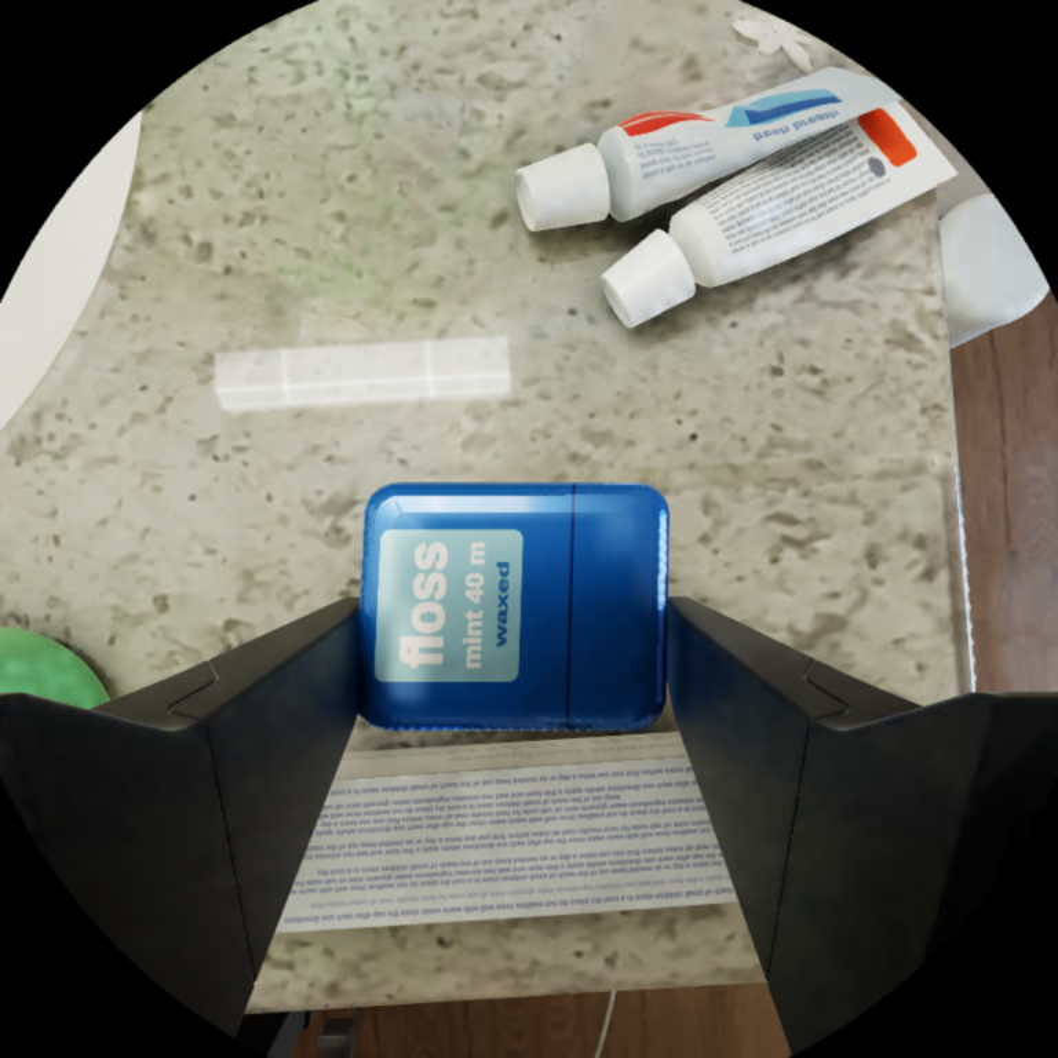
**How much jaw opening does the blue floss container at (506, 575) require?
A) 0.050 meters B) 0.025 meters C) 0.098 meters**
A)

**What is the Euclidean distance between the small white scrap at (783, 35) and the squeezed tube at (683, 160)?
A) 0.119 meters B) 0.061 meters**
B)

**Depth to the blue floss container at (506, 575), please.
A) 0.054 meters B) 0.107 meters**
B)

